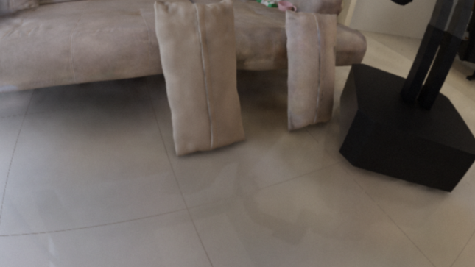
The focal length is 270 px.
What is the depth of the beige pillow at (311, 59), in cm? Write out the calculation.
Physical span ~ 47.4 cm
Opposite edges: (311, 12), (311, 124)
Span in the image = 124 - 12 = 112 px
Distance = focal length * physical span / span in the image = 270 * 47.4 / 112 = 114.3 cm
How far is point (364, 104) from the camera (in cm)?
94.5
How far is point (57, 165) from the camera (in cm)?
69.9
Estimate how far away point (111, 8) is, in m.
1.070
